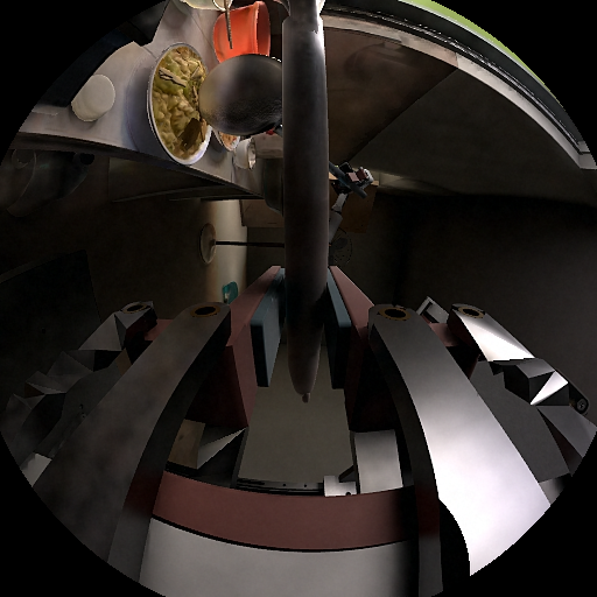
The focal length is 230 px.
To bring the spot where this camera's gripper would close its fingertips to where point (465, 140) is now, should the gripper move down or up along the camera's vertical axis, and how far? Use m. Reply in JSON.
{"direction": "up", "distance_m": 0.784}

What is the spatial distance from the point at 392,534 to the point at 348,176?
47.1cm

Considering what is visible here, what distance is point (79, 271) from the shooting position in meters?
0.36

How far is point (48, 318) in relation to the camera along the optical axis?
26.0 centimetres

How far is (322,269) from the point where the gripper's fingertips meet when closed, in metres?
0.04

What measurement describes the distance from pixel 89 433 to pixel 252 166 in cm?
69.0

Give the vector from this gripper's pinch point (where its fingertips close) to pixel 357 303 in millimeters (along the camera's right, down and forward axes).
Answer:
(12, 6, -49)

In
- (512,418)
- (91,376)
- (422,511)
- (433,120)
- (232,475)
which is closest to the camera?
(422,511)

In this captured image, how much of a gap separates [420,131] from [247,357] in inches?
50.62

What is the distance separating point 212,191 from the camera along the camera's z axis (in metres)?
1.23

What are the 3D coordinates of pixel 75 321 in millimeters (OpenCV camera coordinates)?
(-531, 54, 345)

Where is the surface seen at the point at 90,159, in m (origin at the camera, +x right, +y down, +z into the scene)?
(-0.464, -0.311, 0.276)

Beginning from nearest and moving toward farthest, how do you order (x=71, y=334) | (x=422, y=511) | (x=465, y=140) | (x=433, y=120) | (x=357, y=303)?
(x=422, y=511) → (x=357, y=303) → (x=71, y=334) → (x=433, y=120) → (x=465, y=140)

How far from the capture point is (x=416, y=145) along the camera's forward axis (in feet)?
3.25

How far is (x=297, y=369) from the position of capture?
4.08 inches

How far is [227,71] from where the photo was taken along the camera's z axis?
0.465 ft

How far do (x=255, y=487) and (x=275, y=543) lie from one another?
1.533 feet

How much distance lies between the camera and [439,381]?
20mm

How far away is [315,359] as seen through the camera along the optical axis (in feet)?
0.34

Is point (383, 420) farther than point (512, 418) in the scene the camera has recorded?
No

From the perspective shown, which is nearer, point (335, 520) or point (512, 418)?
point (335, 520)

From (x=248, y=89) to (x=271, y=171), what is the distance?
2.895 feet

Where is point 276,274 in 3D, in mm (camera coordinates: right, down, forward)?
(-9, -10, 91)

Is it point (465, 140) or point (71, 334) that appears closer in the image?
point (71, 334)

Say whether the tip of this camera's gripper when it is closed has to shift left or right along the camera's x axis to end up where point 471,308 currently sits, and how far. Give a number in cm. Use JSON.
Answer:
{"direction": "right", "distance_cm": 3.5}

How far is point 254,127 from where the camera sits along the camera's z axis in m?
0.22

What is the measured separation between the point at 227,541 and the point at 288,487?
0.45 meters
